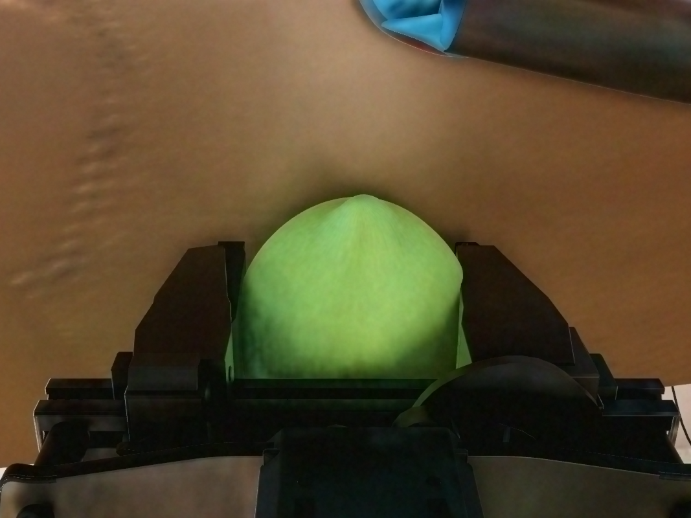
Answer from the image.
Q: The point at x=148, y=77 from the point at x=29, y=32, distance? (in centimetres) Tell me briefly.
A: roughly 2.0 cm
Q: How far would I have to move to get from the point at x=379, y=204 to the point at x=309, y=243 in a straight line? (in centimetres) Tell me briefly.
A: Somewhere around 1.4 cm.
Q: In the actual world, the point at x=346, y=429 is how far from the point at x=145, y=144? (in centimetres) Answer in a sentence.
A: I get 7.1 cm.
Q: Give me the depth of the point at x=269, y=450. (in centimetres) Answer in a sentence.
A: That's 12.0 cm.
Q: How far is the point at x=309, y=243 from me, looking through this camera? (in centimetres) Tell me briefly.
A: 15.0 cm.
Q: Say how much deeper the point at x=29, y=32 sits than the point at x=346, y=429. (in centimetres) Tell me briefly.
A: About 2.3 cm further away.
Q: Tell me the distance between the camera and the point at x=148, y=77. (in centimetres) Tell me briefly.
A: About 15.4 cm from the camera.
